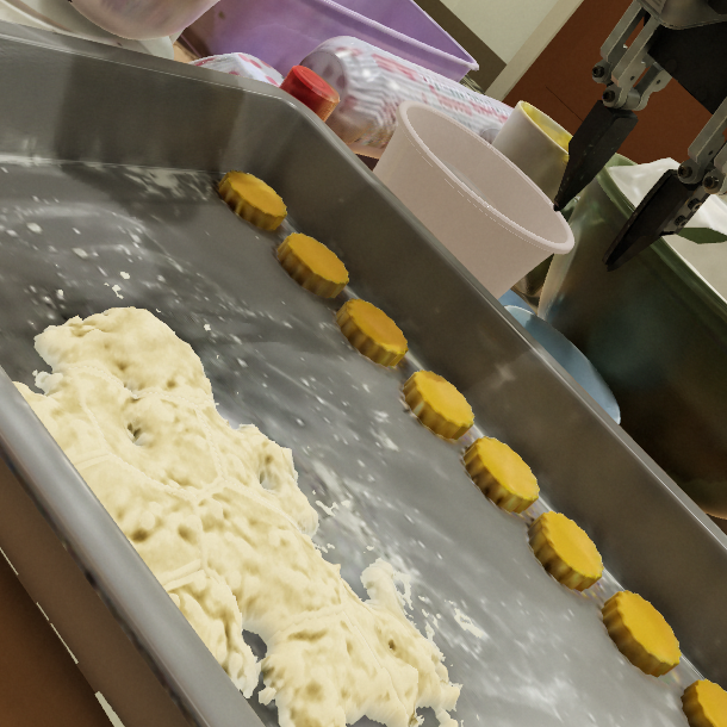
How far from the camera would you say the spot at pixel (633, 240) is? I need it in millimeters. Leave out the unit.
432
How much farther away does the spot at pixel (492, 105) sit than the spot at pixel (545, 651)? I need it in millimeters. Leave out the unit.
383
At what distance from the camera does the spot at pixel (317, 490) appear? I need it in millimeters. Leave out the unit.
341
